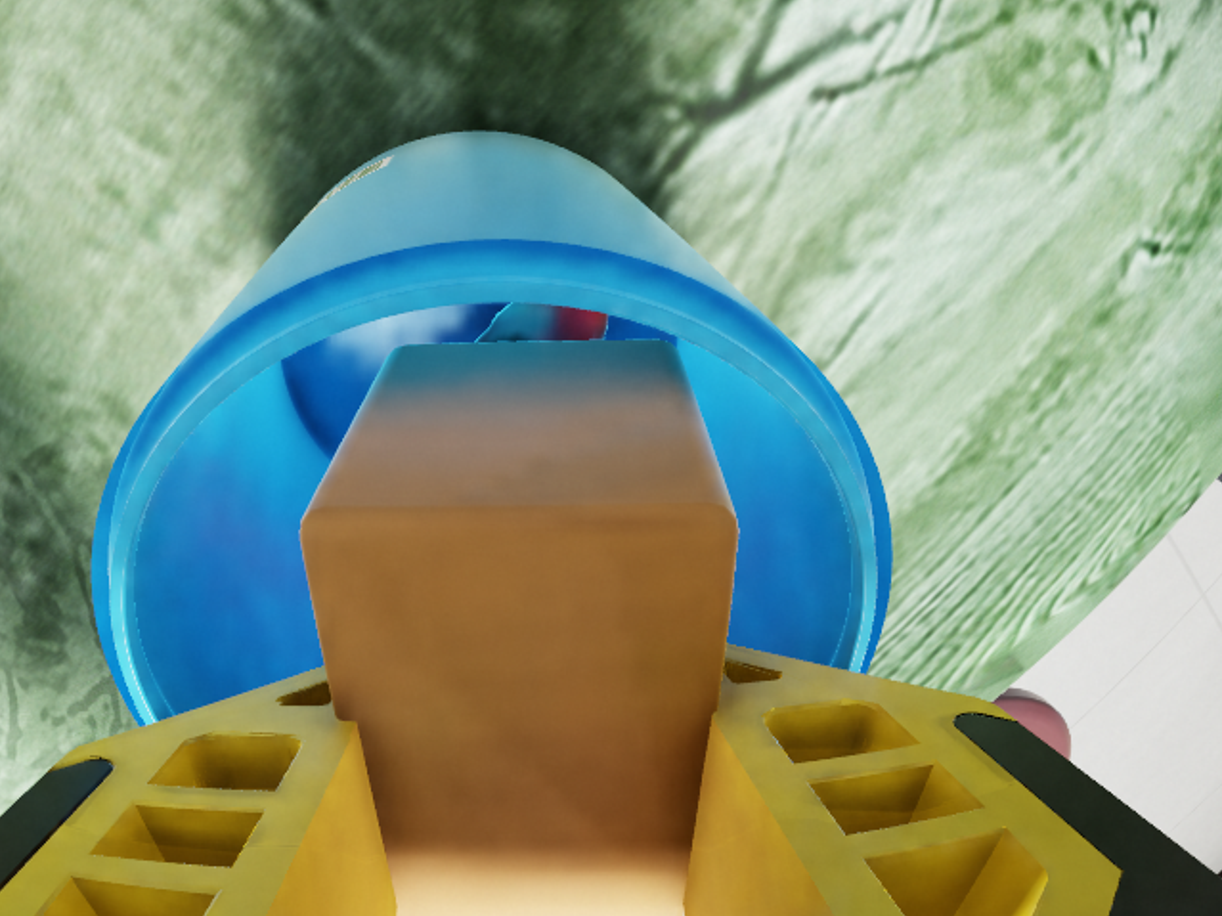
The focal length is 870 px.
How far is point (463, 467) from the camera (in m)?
0.072
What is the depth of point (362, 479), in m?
0.071
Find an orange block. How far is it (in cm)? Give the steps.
Pixel: (534, 727)
Edge pixels: (323, 659), (724, 652)
Size in the image = sqrt((724 - 323)^2 + (659 - 652)^2) = 401 px
Actual size: about 3.4 cm
Depth = focal length * actual size / size in the image = 870 * 3.4 / 401 = 7.4 cm
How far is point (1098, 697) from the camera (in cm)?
131.1
